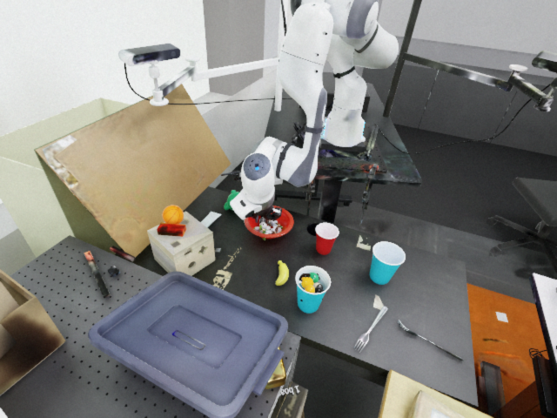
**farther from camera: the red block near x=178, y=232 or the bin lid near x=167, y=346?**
red block

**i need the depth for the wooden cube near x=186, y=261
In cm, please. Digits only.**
93.7

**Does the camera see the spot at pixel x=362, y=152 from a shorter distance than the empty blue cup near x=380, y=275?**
no

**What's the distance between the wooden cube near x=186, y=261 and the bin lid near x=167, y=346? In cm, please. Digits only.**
31.5

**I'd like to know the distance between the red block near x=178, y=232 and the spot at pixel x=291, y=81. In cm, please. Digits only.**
52.3

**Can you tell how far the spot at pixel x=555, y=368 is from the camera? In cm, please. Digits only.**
92.0

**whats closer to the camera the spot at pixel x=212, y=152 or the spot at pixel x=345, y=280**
spot at pixel x=345, y=280

